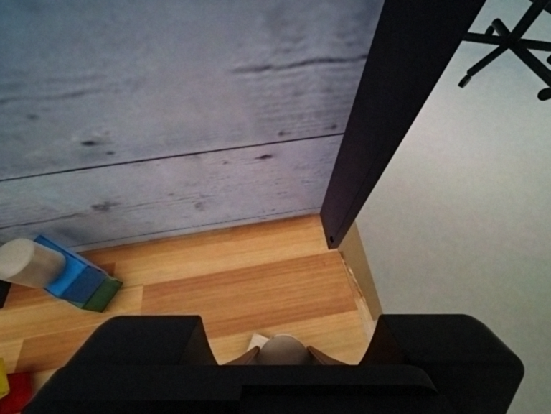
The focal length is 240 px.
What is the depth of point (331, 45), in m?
0.12
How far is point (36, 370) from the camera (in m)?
0.21
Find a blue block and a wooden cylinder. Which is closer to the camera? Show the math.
Blue block: at (77, 288), depth ≈ 19.4 cm
Wooden cylinder: at (36, 264), depth ≈ 17.1 cm
Compare the depths: 17.1 < 19.4
Closer: wooden cylinder
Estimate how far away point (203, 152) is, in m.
0.17
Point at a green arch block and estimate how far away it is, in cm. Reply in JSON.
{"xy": [112, 284], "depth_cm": 23.0}
